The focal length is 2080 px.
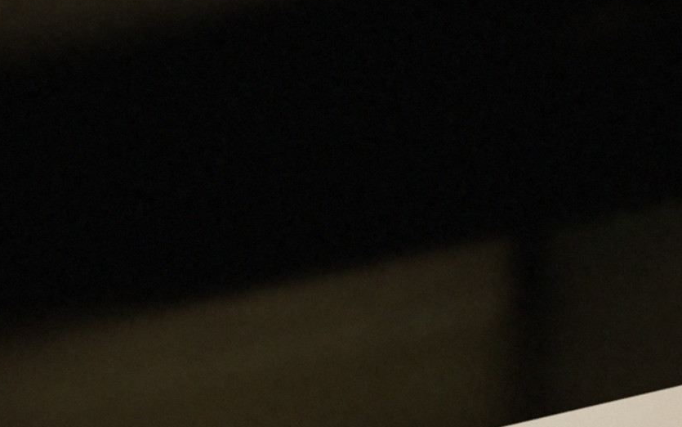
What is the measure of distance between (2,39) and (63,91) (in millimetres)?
177

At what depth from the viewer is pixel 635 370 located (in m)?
4.990

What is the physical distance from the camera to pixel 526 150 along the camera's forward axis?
4410mm

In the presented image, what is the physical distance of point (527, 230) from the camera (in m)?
4.576

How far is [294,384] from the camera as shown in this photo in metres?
4.740

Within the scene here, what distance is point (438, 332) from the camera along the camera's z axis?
15.531 feet

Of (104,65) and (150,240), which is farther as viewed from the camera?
(150,240)

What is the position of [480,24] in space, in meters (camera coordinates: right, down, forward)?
(0.278, -0.376, 4.145)

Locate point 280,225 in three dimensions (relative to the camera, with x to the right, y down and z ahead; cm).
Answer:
(-12.7, 2.5, 439.0)

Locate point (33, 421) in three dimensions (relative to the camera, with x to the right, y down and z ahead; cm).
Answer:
(-68.1, 46.1, 461.9)

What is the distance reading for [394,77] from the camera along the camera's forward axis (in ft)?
13.733

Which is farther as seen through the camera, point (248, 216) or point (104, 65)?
point (248, 216)

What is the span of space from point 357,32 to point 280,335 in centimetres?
83.9

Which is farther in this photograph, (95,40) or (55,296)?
(55,296)

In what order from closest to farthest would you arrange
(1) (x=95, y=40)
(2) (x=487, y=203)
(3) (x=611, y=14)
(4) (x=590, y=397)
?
1. (1) (x=95, y=40)
2. (3) (x=611, y=14)
3. (2) (x=487, y=203)
4. (4) (x=590, y=397)

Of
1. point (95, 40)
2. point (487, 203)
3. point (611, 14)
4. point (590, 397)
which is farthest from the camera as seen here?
point (590, 397)

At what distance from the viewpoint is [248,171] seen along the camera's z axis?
4.265 meters

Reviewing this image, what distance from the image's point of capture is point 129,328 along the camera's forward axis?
14.737 ft

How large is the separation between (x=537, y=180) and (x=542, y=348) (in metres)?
0.543

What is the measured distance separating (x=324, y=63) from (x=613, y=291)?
3.435 ft

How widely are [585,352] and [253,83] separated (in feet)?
4.045

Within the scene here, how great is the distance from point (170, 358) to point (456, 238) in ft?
2.242

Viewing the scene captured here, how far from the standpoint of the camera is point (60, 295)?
4.378 meters
